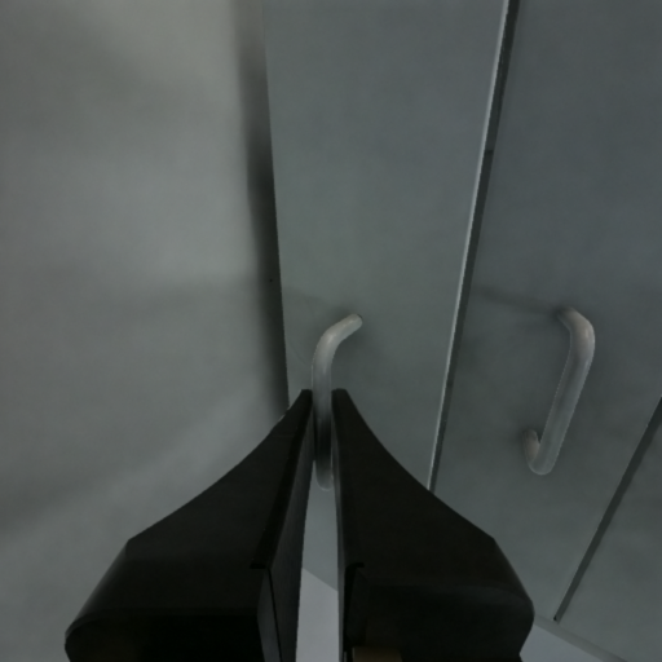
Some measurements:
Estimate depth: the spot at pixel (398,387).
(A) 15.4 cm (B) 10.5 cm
B
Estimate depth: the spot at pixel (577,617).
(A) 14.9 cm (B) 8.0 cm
A
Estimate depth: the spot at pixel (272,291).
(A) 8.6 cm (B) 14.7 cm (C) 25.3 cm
B
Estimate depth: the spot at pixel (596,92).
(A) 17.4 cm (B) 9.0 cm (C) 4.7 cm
B
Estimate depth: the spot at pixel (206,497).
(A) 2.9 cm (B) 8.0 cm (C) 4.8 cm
C
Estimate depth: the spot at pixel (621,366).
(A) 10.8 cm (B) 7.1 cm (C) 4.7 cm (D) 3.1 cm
A
